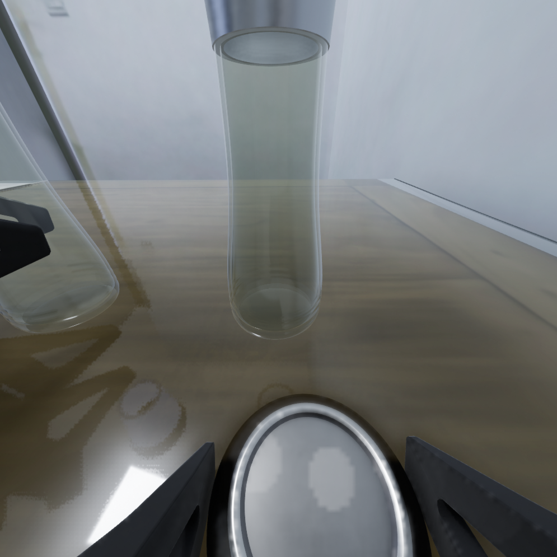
The glass container located at (x=283, y=115) and the surface at (x=294, y=451) are 11.1 centimetres apart.
The range from the camera to the glass container located at (x=283, y=115) is 7.1 centimetres.
The surface at (x=302, y=417) lies at roughly 7.8 centimetres from the camera.
The camera's distance to the surface at (x=294, y=451) comes out to 7.0 centimetres.
The z-distance from the camera to the surface at (x=413, y=508) is 6.0 centimetres.
